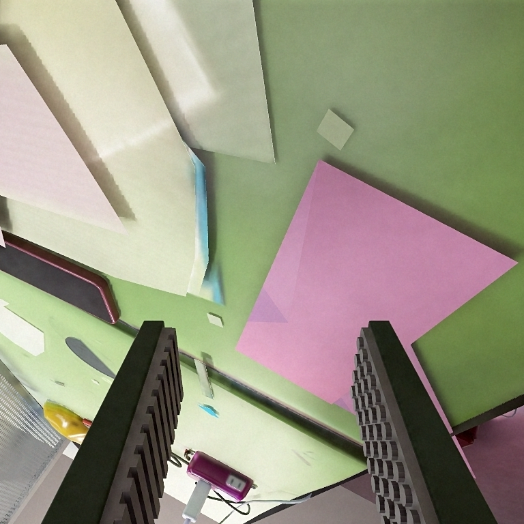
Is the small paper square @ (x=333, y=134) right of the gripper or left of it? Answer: Confirmed: right.
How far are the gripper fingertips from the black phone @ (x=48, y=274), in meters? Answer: 0.338 m.
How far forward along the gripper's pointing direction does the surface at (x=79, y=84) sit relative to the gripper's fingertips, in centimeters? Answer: Still 12.9 cm.
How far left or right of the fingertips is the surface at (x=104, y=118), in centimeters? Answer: 7.5 cm left.
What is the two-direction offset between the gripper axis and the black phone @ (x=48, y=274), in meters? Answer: It's 0.190 m left and 0.124 m down in the gripper's frame.
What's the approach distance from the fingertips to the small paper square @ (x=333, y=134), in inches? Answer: Approx. 3.4 in.
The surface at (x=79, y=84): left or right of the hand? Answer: Left!
